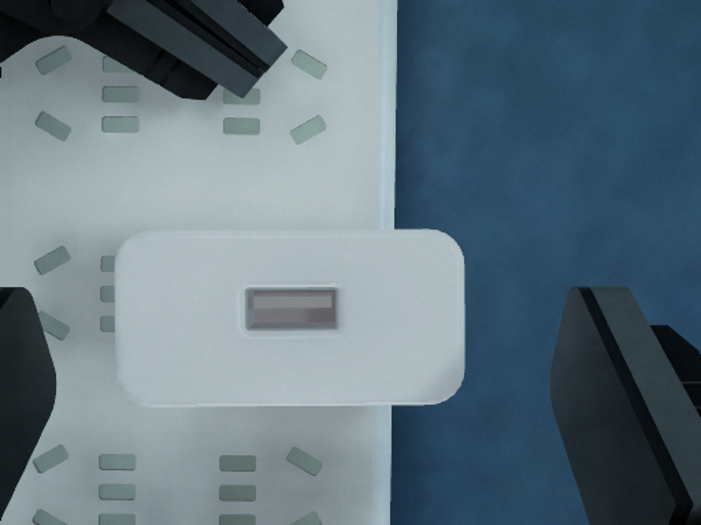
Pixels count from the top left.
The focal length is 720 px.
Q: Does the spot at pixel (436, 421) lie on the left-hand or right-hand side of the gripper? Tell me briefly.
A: Right, judging by the image.
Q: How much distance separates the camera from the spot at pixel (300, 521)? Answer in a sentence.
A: I'd estimate 6.2 in.
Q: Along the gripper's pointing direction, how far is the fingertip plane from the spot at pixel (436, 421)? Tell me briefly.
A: About 1.9 in.
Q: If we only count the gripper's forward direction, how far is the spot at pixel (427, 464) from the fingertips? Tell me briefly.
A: 1.7 in more.
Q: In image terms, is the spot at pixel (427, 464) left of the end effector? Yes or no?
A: No.
